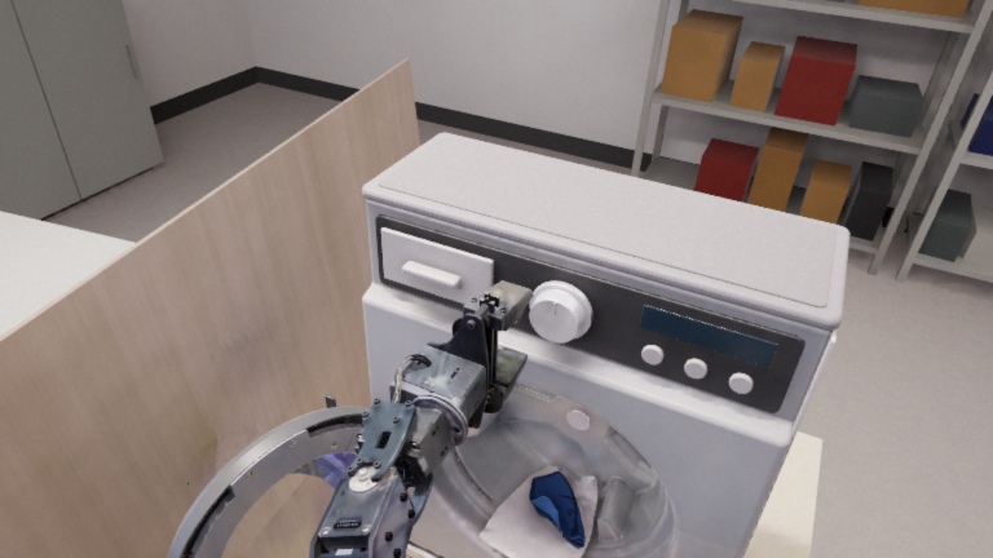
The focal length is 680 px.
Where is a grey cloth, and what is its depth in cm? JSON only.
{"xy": [525, 539], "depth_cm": 70.5}
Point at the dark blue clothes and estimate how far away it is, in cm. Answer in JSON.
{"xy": [556, 501], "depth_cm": 74.1}
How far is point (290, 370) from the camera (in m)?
1.30
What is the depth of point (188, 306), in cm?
102.3
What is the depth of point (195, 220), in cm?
101.6
